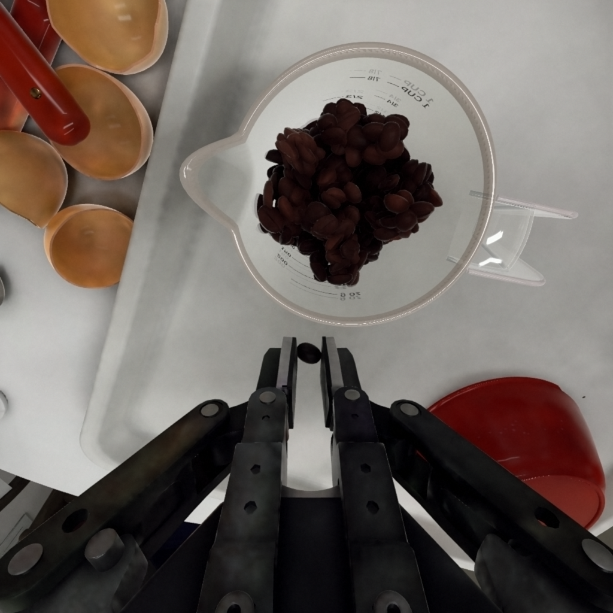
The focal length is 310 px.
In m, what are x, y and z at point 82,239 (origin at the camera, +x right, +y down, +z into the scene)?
(-0.133, -0.040, 0.183)

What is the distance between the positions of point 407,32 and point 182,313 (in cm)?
19.7

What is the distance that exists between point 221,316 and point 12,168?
0.12m

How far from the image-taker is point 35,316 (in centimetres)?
21.2

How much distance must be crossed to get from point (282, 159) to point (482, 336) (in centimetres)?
18.3

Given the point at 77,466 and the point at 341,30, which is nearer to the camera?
the point at 341,30

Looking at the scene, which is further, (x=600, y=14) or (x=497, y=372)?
(x=497, y=372)

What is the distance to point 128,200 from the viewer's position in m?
0.18

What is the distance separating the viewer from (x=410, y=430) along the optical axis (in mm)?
90

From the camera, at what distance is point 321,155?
12.2 centimetres

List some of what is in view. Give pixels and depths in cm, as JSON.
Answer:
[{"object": "red handled utensil", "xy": [57, 105], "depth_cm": 11.6}]

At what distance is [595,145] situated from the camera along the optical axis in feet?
0.54

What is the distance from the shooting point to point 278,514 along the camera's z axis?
0.07 meters

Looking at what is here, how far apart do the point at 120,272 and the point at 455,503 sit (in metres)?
0.19

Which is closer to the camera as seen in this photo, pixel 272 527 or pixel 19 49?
pixel 272 527

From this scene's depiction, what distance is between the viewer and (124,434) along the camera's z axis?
24.3cm

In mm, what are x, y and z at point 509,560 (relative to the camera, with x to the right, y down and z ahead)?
(45, 56, 67)

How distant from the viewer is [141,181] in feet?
0.57
